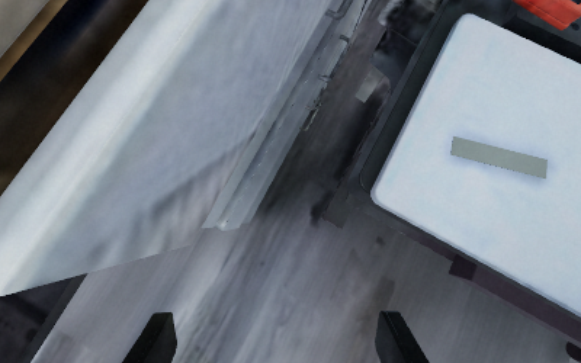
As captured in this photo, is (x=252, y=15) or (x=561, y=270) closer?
(x=252, y=15)

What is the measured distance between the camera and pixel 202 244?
32.92 inches

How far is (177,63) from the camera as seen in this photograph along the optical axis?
0.264 ft

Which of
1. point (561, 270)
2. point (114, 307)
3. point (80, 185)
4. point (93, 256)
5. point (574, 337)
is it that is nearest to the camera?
point (80, 185)

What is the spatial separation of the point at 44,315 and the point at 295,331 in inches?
32.69

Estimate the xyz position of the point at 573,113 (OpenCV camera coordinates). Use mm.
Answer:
(179, -44, 159)

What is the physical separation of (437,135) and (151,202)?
16.6 cm

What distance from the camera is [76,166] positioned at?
68 millimetres

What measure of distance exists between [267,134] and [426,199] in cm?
25.9

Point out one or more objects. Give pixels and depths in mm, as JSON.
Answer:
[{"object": "white furniture", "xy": [57, 219], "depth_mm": 67}, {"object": "white rectangular panel", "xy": [536, 129], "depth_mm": 156}]

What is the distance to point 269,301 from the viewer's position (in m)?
0.82

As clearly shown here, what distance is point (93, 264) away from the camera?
0.303ft

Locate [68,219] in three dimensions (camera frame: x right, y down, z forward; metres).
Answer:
(-0.067, 0.011, 0.070)

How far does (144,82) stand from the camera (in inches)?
2.86

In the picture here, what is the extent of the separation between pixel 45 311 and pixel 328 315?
93.8cm

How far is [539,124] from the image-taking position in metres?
0.16

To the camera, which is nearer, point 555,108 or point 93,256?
point 93,256

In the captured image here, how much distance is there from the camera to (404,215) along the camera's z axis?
14.4 centimetres
